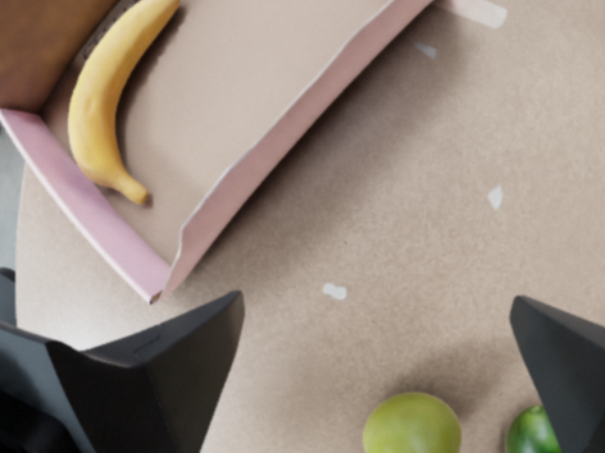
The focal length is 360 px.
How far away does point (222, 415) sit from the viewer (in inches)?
11.14

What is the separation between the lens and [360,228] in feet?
0.822

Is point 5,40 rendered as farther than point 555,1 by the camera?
No

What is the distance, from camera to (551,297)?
0.245 m

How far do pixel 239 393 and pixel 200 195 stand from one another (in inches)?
6.38

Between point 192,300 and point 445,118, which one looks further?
point 192,300

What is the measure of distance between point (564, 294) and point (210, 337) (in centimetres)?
28.9

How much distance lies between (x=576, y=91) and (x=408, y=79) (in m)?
0.147

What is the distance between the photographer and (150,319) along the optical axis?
0.276m

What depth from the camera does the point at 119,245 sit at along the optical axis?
23.2 centimetres

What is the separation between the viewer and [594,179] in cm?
22.8

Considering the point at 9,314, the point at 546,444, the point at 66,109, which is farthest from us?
the point at 9,314

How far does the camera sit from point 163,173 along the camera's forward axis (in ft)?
0.836

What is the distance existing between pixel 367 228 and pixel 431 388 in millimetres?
145

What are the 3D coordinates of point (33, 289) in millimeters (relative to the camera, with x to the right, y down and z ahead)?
(-263, 65, 286)

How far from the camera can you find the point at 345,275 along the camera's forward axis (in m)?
0.256

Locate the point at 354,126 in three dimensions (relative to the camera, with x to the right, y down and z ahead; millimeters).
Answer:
(35, -69, 241)
